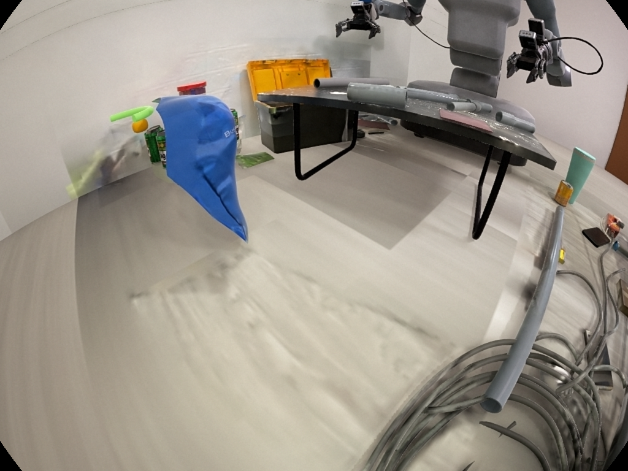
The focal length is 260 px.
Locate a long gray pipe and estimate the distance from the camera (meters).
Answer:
(499,397), 0.204 meters

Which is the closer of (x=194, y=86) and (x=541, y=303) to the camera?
(x=541, y=303)

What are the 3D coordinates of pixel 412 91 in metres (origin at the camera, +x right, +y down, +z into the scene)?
(0.229, -0.335, 0.508)

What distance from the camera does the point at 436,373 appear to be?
0.27 meters

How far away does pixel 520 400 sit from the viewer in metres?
0.21

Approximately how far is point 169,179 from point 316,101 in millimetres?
506

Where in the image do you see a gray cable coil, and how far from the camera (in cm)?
[397,443], 20.1 cm

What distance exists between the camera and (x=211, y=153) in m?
0.39

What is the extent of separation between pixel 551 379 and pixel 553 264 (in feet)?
0.88

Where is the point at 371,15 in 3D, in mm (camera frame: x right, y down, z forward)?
(193, -744, 634)

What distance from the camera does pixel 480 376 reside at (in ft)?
0.82

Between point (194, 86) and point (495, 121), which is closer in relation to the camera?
point (495, 121)

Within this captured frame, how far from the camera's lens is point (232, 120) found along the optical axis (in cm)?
45.6

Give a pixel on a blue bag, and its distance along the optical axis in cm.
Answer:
[214, 181], 39.1 cm

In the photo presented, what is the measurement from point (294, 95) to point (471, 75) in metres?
0.79

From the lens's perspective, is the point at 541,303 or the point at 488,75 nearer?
the point at 541,303

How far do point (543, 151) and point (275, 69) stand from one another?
3.041 feet

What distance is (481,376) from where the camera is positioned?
0.816 feet

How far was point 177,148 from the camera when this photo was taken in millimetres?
348

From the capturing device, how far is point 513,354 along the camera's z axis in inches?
9.74
